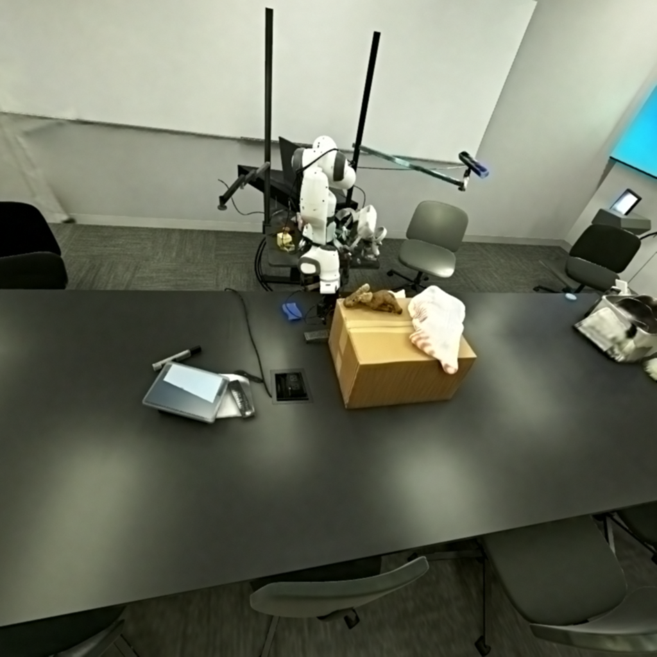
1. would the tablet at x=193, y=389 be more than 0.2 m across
yes
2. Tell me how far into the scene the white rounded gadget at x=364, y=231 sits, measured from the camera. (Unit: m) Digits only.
1.68
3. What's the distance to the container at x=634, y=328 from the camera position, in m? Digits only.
1.68
